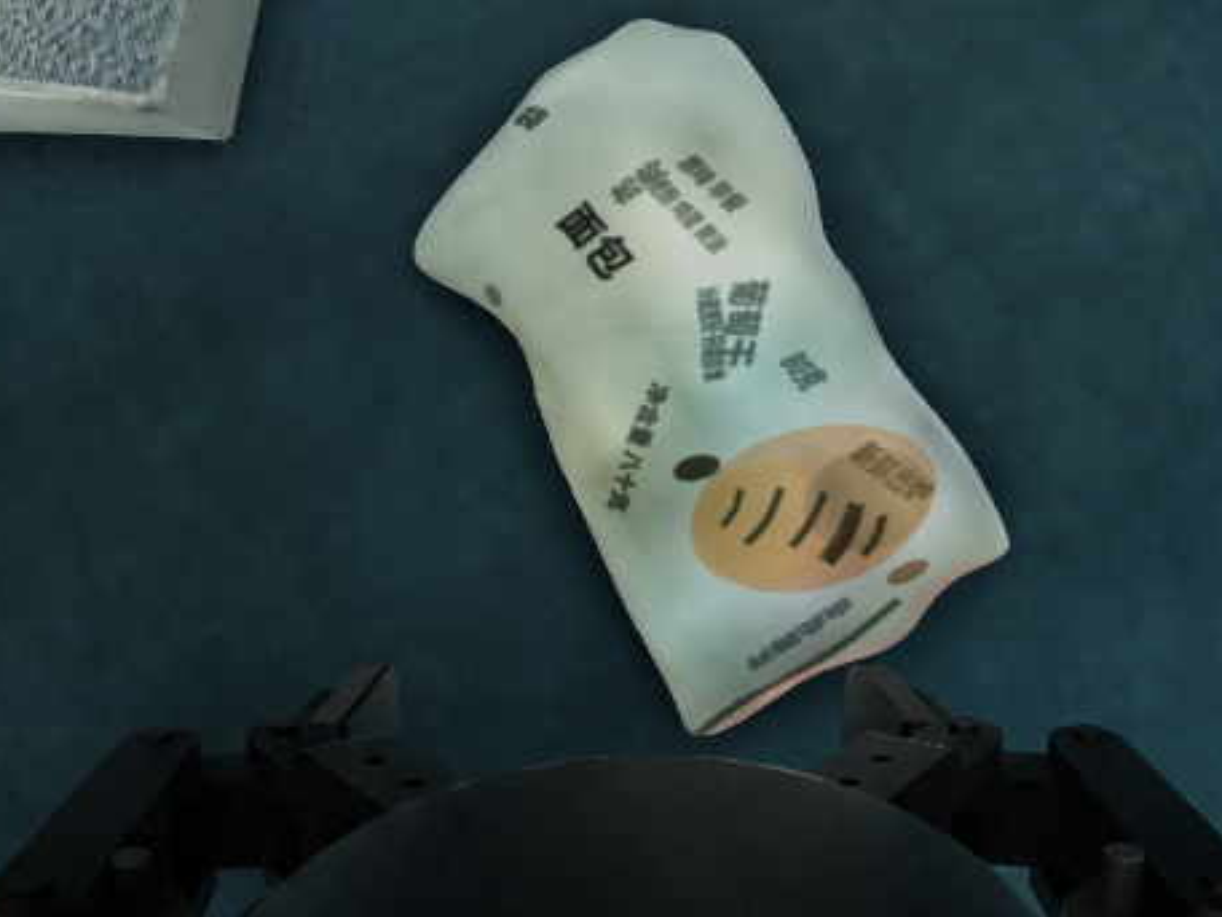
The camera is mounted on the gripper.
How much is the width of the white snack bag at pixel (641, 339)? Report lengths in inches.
roughly 3.4 in

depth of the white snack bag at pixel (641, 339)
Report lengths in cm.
roughly 23.2 cm

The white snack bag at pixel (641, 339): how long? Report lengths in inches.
roughly 6.7 in

